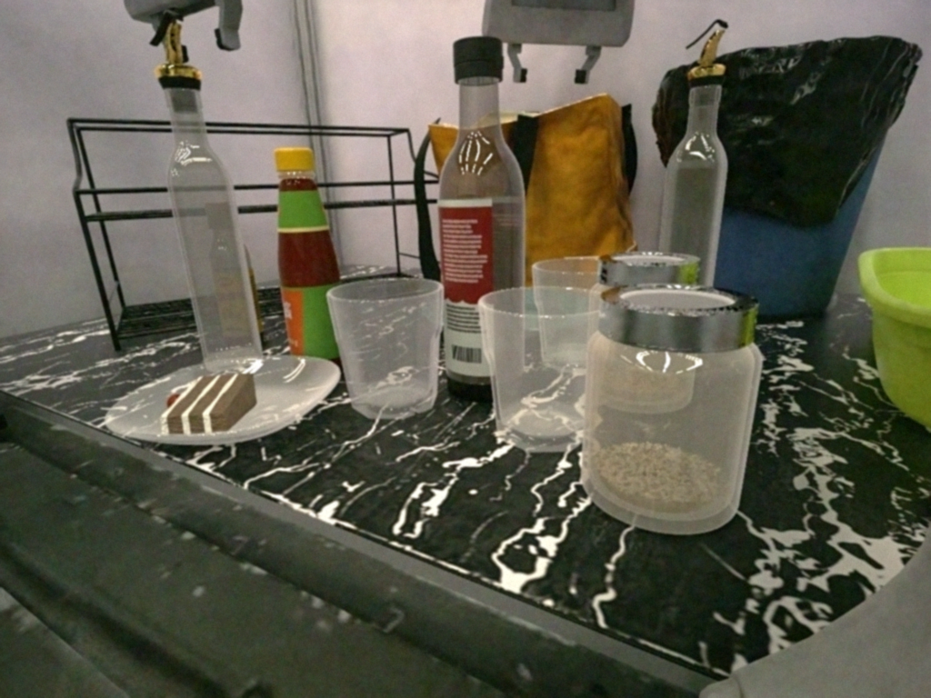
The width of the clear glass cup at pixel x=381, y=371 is 7.2 cm.
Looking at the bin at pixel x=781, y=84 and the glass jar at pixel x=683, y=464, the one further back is the bin.
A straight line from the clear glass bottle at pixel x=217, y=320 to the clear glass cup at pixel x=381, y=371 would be 20.5 cm long.
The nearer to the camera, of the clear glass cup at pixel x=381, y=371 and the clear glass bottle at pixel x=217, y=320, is the clear glass cup.
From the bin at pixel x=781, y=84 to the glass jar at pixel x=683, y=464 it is 44.7 cm.
